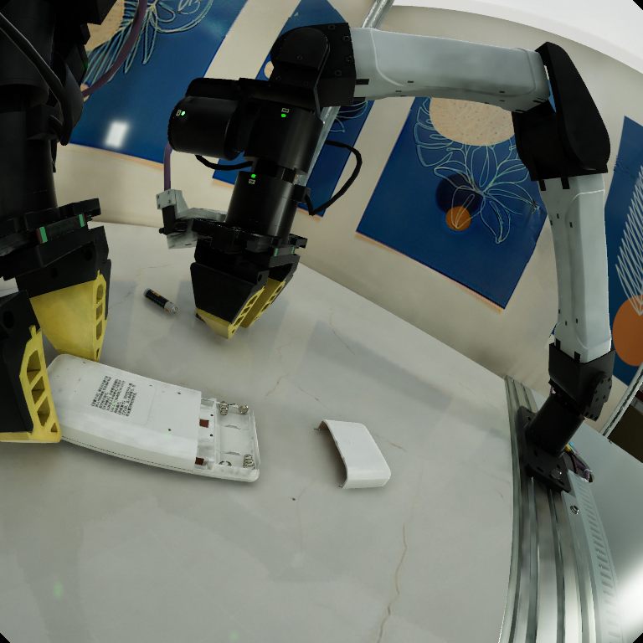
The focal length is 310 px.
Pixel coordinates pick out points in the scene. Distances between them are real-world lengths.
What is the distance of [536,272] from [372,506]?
2.074 feet

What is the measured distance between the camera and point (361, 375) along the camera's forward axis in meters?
0.321

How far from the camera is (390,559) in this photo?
0.125 metres

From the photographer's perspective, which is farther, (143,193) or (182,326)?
(143,193)

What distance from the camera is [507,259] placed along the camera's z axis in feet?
1.932

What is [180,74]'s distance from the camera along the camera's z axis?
41.6 centimetres

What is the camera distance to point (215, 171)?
624 mm

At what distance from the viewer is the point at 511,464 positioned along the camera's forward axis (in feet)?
0.832

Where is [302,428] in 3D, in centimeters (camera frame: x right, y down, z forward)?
(-1.3, 7.4, 20.6)

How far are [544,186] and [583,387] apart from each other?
0.222 m

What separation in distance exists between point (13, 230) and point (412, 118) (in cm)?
84.3

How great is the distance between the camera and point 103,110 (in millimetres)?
349

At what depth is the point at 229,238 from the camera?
0.679 ft

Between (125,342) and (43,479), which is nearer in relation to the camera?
(43,479)

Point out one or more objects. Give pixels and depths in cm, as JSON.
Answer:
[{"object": "white remote control", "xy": [230, 444], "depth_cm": 15.8}]

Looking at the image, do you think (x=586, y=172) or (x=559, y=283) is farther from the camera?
(x=559, y=283)

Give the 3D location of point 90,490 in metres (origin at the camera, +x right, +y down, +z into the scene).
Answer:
(-0.103, 0.075, 0.095)

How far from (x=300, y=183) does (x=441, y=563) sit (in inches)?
35.10
